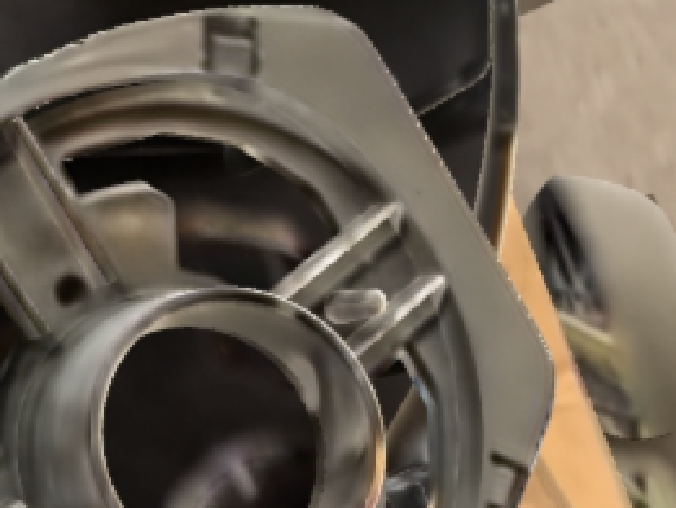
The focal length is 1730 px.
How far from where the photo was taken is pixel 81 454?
0.240 metres

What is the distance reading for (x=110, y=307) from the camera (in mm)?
273

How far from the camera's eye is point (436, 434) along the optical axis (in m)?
0.303

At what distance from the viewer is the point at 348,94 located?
0.958 feet

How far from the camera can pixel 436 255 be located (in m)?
0.298

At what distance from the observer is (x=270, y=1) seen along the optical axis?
0.340 m

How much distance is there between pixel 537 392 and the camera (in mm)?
306

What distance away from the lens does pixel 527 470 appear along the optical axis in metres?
0.303

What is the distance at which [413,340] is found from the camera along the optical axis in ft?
0.992
